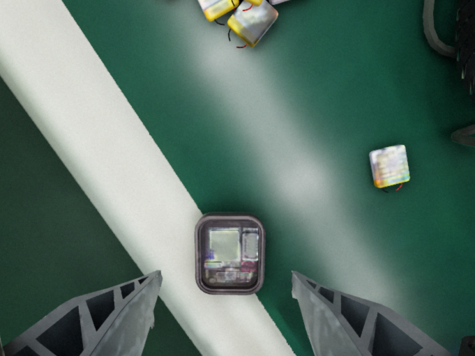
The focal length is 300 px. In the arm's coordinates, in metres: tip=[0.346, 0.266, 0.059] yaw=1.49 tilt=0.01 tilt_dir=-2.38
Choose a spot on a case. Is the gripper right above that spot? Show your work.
Case: at (238, 269)
Going straight down, the gripper lands at: (227, 255)
Gap right in the picture ≈ 0.007 m
Gap up in the picture ≈ -0.007 m
Picture right, in the arm's axes = (cos(yaw), sin(yaw)) = (cos(1.49), sin(1.49)) = (0.081, 0.997)
Picture up, in the arm's axes = (-sin(yaw), cos(yaw)) = (-0.997, 0.081)
Move = gap right × picture right + gap up × picture up = 0.007 × (0.081, 0.997) + (-0.007) × (-0.997, 0.081) = (0.008, 0.006) m
Goal = tip + move = (0.346, 0.266) + (0.008, 0.006) = (0.354, 0.272) m
Length of the move = √(0.008² + 0.006²) = 0.010 m
Lined up (within 0.02 m)? 0.010 < 0.02, so yes
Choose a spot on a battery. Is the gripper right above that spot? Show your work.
Battery: at (245, 23)
Going straight down, the gripper lands at: (227, 255)
Gap right in the picture ≈ 0.007 m
Gap up in the picture ≈ 0.111 m
Picture right, in the arm's axes = (cos(yaw), sin(yaw)) = (cos(1.49), sin(1.49)) = (0.081, 0.997)
Picture up, in the arm's axes = (-sin(yaw), cos(yaw)) = (-0.997, 0.081)
Move = gap right × picture right + gap up × picture up = 0.007 × (0.081, 0.997) + 0.111 × (-0.997, 0.081) = (-0.110, 0.016) m
Goal = tip + move = (0.346, 0.266) + (-0.110, 0.016) = (0.236, 0.282) m
Length of the move = √((-0.110)² + 0.016²) = 0.111 m
Lined up (within 0.02 m)? 0.111 ≥ 0.02, so no
